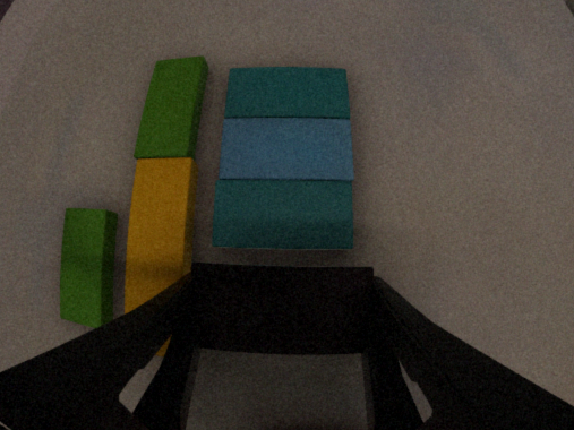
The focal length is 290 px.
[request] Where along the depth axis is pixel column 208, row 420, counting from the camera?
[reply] 122 mm.
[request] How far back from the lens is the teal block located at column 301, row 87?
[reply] 137 mm.
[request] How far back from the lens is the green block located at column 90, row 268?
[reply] 123 mm.
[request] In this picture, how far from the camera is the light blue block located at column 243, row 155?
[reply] 131 mm.
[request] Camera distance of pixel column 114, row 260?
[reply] 136 mm.
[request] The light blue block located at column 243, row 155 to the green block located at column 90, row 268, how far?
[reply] 98 mm.
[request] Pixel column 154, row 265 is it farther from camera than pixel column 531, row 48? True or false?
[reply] False.
